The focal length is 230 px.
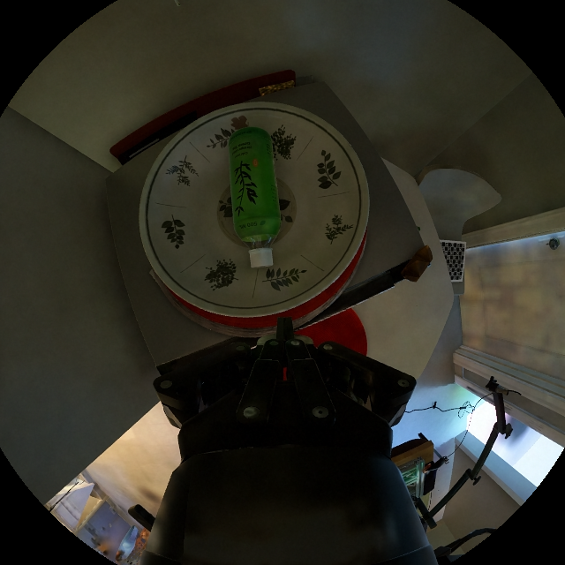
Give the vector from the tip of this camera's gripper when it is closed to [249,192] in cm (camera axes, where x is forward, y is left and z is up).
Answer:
(9.4, 4.3, 15.0)

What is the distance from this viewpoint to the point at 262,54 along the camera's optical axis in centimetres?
27.0

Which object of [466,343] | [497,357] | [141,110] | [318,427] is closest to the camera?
[318,427]

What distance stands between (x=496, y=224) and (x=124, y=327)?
147.5 centimetres

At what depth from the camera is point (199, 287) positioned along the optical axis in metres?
0.296

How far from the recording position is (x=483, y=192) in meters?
0.620

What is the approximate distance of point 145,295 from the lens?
35.7cm

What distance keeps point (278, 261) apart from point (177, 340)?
221mm

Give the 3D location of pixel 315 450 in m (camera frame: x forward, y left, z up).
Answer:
(0.039, -0.007, -0.036)

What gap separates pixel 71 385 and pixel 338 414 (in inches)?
14.32

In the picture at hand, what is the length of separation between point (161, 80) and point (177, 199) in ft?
0.833

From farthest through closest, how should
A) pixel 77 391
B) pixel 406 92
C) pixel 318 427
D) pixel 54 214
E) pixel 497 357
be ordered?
1. pixel 497 357
2. pixel 406 92
3. pixel 54 214
4. pixel 77 391
5. pixel 318 427

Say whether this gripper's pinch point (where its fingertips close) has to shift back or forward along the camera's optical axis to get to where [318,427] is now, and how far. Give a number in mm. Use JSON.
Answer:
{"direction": "back", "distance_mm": 107}

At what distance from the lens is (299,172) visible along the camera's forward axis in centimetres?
33.3

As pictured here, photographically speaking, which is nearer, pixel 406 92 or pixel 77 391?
pixel 77 391

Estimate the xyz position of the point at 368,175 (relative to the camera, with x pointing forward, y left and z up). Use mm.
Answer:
(351, -153, 191)

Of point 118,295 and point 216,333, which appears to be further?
point 118,295

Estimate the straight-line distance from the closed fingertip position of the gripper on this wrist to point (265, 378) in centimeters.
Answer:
8.3

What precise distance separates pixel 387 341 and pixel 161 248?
0.667 metres

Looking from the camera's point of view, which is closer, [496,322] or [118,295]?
[118,295]

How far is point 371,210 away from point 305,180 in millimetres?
123

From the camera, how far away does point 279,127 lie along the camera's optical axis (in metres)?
0.306

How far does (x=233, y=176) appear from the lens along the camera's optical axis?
27.9cm

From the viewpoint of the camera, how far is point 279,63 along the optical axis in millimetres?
302

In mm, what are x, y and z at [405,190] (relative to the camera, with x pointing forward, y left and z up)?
(652, -424, 317)

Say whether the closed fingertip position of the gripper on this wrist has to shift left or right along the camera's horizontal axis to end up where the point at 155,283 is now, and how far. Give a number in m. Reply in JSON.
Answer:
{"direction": "left", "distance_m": 0.226}

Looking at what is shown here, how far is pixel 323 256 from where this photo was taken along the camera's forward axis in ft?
0.995
